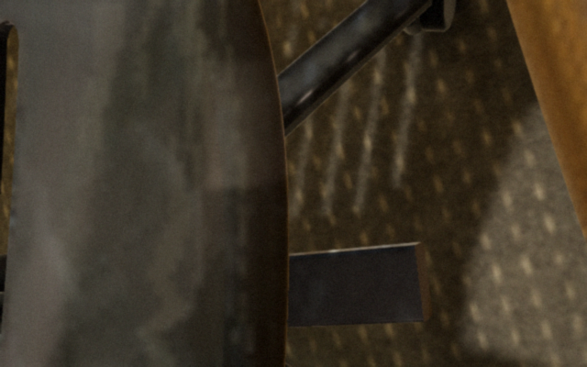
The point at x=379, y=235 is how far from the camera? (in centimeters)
57.0 centimeters
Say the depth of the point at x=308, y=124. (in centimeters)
59.7 centimeters
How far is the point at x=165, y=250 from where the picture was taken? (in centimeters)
10.7 centimeters
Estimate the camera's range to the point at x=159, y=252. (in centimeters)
10.7 centimeters
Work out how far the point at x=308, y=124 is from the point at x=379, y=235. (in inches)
4.7 inches
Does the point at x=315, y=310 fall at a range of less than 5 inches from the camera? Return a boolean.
false
